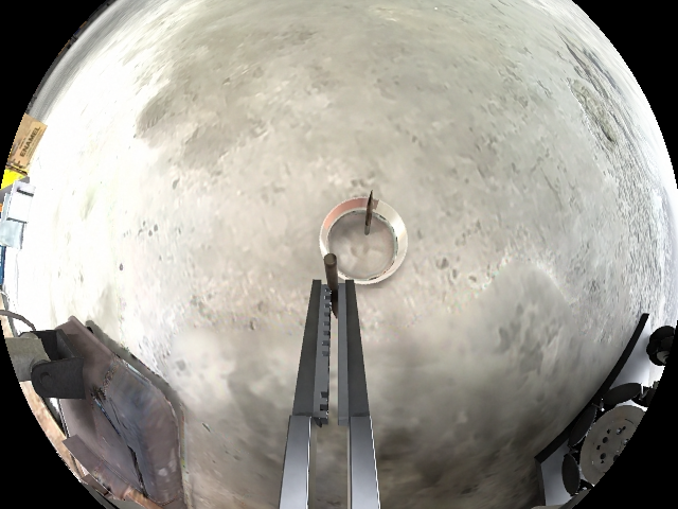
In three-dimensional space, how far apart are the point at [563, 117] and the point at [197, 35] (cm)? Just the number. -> 68.8
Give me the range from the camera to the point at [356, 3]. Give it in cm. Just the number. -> 25.4
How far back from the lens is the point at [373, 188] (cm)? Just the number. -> 21.6
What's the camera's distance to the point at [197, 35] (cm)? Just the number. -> 27.4
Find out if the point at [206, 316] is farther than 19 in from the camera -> No
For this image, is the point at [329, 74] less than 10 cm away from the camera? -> No
